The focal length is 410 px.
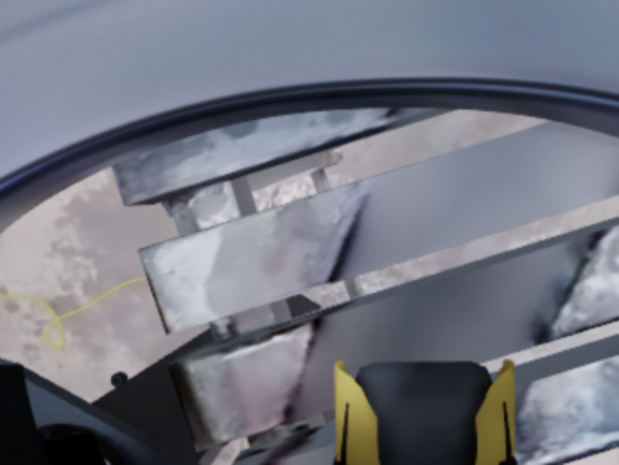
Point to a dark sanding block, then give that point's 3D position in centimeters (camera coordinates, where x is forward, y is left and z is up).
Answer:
(435, 453), at (13.5, -4.4, -7.5)

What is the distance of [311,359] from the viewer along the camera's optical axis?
0.243m

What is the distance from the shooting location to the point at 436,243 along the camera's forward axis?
8.76 inches

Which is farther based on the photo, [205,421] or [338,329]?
[205,421]

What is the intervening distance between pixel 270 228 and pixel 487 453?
159 millimetres

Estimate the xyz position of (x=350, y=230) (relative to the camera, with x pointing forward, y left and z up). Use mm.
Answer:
(233, -26, 1)

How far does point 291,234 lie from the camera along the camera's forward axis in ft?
0.791

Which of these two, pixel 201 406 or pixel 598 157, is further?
pixel 201 406

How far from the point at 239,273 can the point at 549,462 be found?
209mm

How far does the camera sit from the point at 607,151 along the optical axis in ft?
0.648

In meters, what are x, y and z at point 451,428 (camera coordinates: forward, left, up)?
(0.134, -0.049, -0.067)

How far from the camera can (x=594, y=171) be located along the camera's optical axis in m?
0.200

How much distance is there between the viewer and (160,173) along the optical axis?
0.257m

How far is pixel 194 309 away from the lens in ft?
0.841

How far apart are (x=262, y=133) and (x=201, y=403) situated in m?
0.157

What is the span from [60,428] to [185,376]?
0.822 feet

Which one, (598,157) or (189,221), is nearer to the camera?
(598,157)

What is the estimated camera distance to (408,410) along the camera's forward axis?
0.139m
